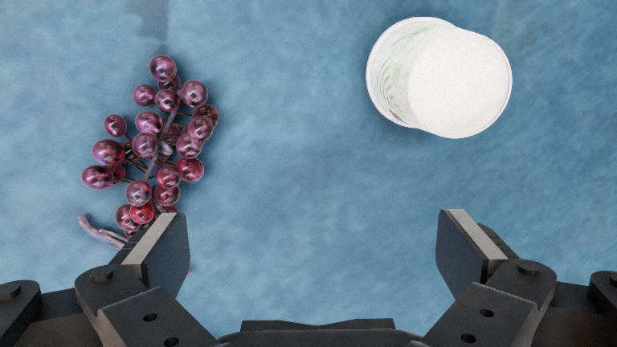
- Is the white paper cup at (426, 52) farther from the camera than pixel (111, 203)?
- No.
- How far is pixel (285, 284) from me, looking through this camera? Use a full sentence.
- The range from the camera to pixel (285, 284) is 35.5 cm.
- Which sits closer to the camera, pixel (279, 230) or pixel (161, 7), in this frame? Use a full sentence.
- The nearer to the camera, of pixel (279, 230) and pixel (161, 7), is pixel (161, 7).
